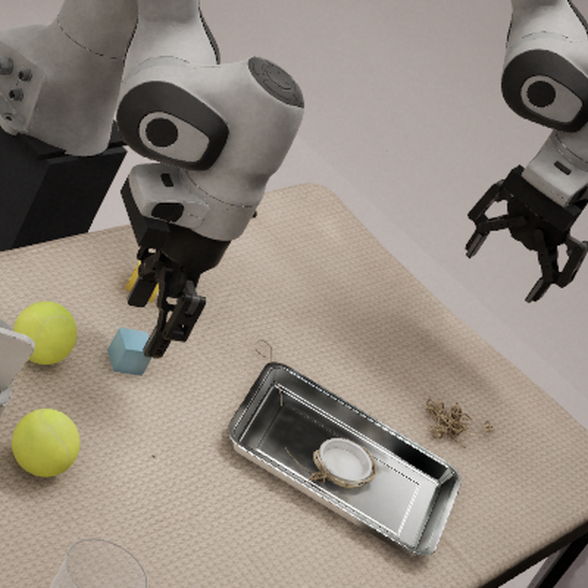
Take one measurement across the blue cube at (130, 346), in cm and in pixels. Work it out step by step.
Real size ~ 4.8 cm
Opposite edges: (126, 373), (133, 329)
Apparent size = sqrt((133 - 126)**2 + (373 - 329)**2) = 45 px
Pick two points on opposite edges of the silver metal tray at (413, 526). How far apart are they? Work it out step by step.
Real size ~ 25.6 cm
Opposite edges: (245, 398), (446, 520)
Apparent size = sqrt((446 - 245)**2 + (520 - 398)**2) = 235 px
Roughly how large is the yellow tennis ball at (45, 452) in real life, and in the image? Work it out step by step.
Real size ~ 6.8 cm
Opposite edges: (45, 408), (45, 477)
Apparent size = 477 - 408 = 69 px
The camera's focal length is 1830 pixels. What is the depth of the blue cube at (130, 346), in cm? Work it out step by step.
Depth = focal length * real size / apparent size = 1830 * 4.8 / 45 = 195.2 cm
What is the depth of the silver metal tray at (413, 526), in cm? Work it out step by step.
Depth = focal length * real size / apparent size = 1830 * 25.6 / 235 = 199.4 cm
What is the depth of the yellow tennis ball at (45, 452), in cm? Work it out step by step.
Depth = focal length * real size / apparent size = 1830 * 6.8 / 69 = 180.3 cm
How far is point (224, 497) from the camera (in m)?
1.910
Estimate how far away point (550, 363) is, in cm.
374.0
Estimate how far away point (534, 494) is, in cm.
214.2
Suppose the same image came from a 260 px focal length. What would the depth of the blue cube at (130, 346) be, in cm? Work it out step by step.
Depth = focal length * real size / apparent size = 260 * 4.8 / 45 = 27.7 cm
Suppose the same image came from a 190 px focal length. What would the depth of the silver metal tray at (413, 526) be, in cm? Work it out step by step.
Depth = focal length * real size / apparent size = 190 * 25.6 / 235 = 20.7 cm
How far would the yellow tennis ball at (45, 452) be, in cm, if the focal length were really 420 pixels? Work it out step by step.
Depth = focal length * real size / apparent size = 420 * 6.8 / 69 = 41.4 cm
